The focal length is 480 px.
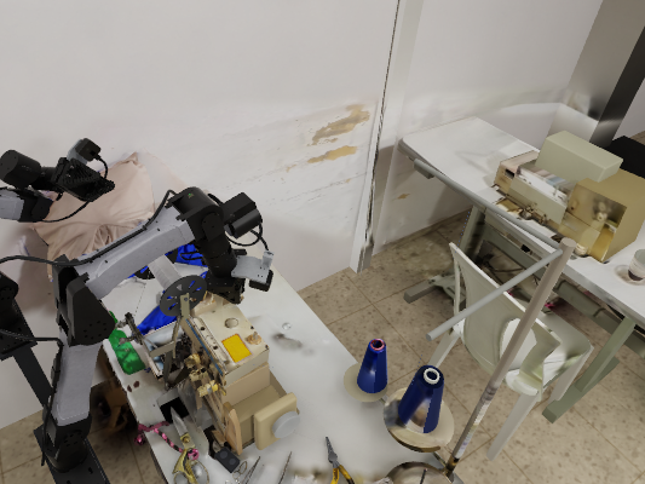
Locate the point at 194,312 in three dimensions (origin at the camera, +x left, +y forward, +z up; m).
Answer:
(0.262, 0.993, -0.145)

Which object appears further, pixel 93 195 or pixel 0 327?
pixel 0 327

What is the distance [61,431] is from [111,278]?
1.073ft

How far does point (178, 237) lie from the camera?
31.99 inches

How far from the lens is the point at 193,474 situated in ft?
3.157

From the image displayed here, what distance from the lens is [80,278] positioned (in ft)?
2.420

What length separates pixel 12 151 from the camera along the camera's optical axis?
1.062m

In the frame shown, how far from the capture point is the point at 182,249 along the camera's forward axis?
1.411m

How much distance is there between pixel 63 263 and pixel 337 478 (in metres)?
0.659

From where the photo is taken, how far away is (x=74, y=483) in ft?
3.074

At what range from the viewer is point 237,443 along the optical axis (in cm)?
98.5

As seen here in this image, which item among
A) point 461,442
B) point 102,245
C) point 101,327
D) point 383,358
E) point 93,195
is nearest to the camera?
point 101,327

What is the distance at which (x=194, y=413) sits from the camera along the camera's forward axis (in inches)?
40.69

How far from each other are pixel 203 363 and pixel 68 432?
0.858ft

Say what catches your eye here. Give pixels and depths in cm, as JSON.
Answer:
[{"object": "thread stand", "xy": [427, 443], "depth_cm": 96.1}, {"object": "small blue thread cone", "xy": [374, 363], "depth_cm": 103.0}, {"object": "tall blue thread cone", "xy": [424, 392], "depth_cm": 90.4}]

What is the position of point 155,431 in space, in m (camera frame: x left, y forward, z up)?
(0.354, 1.031, -0.401)

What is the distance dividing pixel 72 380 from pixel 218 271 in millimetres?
308

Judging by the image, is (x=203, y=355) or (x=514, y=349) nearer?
(x=514, y=349)
